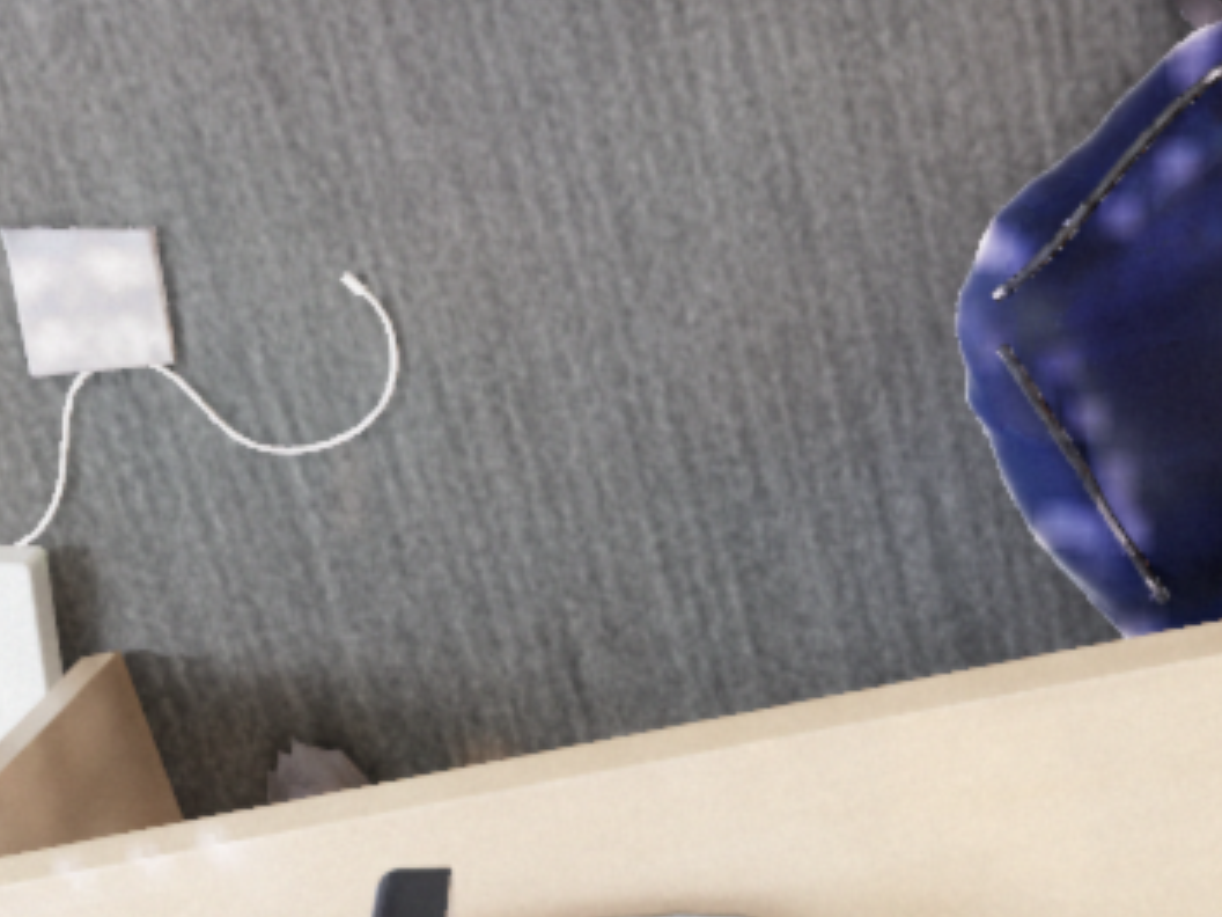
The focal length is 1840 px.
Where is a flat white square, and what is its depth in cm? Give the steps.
Position in the image: (71, 310)
Edge pixels: (17, 303), (162, 285)
Span in the image = √((162 − 17)² + (303 − 285)²) = 146 px
True span ≈ 11.0 cm
Depth = focal length × true span ÷ span in the image = 1840 × 11.0 ÷ 146 = 138.6 cm
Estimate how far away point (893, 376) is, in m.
1.289
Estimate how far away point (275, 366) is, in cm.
132.5
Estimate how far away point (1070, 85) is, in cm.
121.1
